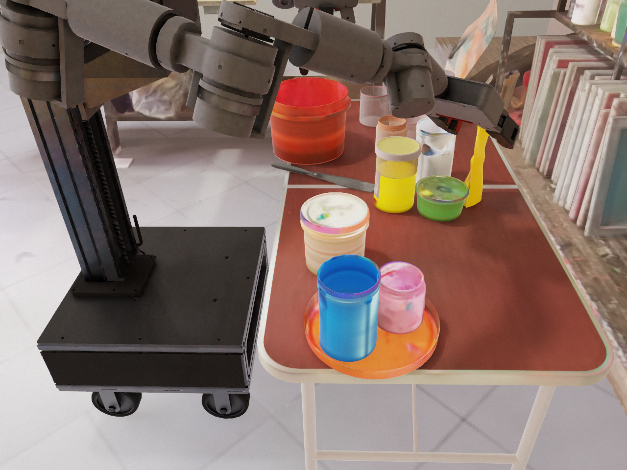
Determine whether the blue paint jar at (349, 308) is narrower than 180 millimeters.
yes
If you measured the blue paint jar at (349, 308) with a tape, what would you get along its longest side?
about 176 millimeters
Which object, the blue paint jar at (349, 308) or the yellow paint jar at (389, 179), has more distance to the camera?
the yellow paint jar
